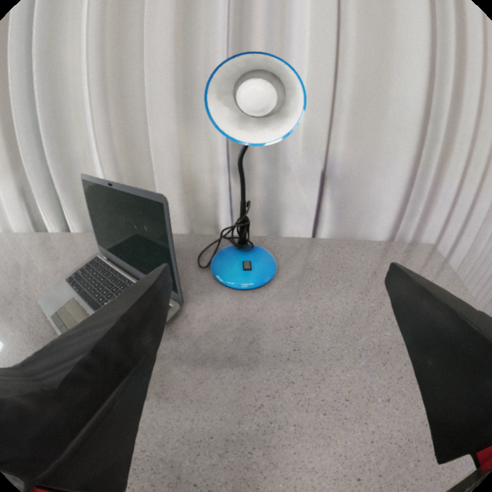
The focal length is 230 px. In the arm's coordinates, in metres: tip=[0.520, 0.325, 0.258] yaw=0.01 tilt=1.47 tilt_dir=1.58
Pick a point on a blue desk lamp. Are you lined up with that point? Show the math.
Blue desk lamp: at (264, 116)
Going straight down, the gripper lands at: (252, 419)
Gap right in the picture ~ 0.012 m
Gap up in the picture ~ 0.320 m
Picture right, in the arm's axes = (cos(yaw), sin(yaw)) = (cos(0.01), sin(0.01)) = (1.000, 0.010)
Picture up, in the arm's axes = (-sin(yaw), cos(yaw)) = (-0.010, 1.000)
Move = gap right * picture right + gap up * picture up = 0.012 * (1.000, 0.010) + 0.320 * (-0.010, 1.000) = (0.009, 0.320) m
Target = tip + move = (0.520, 0.325) + (0.009, 0.320) = (0.529, 0.645) m
Length of the move = sqrt(0.009**2 + 0.320**2) = 0.320 m
Lined up (within 0.02 m)? 0.320 >= 0.02, so no
